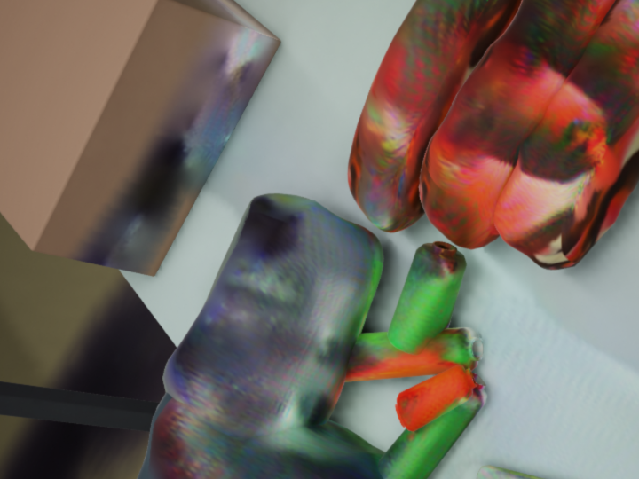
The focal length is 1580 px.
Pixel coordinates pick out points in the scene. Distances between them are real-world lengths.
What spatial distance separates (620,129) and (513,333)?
0.874 ft

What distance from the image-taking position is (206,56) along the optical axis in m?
1.899

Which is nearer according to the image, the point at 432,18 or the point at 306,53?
the point at 432,18

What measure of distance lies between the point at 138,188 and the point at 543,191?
0.606 metres

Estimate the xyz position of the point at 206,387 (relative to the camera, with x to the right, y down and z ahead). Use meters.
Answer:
(-0.126, 0.165, 1.764)

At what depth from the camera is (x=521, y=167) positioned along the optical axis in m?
1.547

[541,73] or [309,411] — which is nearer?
[541,73]

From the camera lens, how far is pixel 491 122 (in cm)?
156.6

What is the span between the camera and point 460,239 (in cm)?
160.3

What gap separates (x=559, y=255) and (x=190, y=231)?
61.7 cm

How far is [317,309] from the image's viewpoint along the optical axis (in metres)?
1.692

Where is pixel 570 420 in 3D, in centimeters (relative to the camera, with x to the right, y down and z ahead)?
(24.9, 18.0, 157.3)

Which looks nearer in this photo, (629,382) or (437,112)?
(629,382)

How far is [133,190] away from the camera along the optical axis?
194.4cm

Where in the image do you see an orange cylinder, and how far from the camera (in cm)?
(443, 397), 161.8 cm

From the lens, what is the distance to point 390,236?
1777mm

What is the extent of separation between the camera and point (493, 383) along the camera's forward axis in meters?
1.645

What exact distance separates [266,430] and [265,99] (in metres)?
0.451
